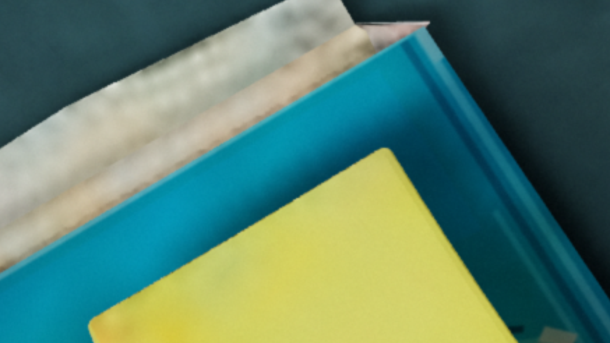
Question: Is pixel (229, 24) more remote from the camera than pixel (264, 275)?
Answer: yes

Question: Depth to pixel (119, 193), please.
Answer: Around 650 mm.

Question: Now find how far pixel (349, 186) is from pixel (317, 135).
Answer: Somewhere around 79 mm.

Question: how much further is pixel (201, 141) than pixel (387, 246) from the cam
Answer: The gap is 101 mm.

Question: What's the range from the camera to pixel (317, 135)?
Answer: I'd estimate 634 mm.

